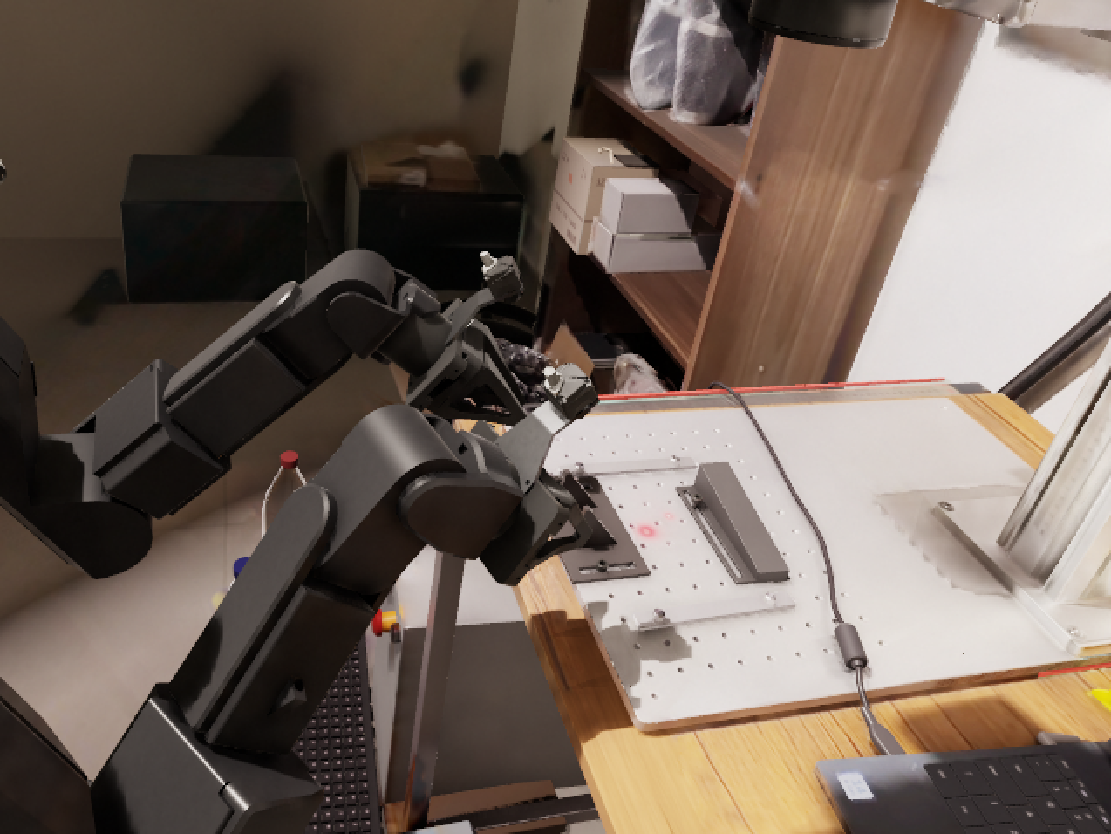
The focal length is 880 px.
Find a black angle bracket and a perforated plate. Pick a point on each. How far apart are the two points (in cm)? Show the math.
Black angle bracket: pixel (731, 522), depth ≈ 77.6 cm
Perforated plate: pixel (754, 681), depth ≈ 65.5 cm
Gap in the image plane ≈ 9.3 cm
Depth gap = 77.6 - 65.5 = 12.1 cm
Distance = √(gap in the image plane² + depth gap²) = √(9.3² + 12.1²) = 15.3 cm
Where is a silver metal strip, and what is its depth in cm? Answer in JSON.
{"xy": [710, 609], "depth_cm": 70.6}
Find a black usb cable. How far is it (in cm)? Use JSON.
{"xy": [883, 742], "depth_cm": 62.0}
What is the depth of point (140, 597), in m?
1.66
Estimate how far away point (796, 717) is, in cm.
64.7
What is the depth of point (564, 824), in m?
1.33
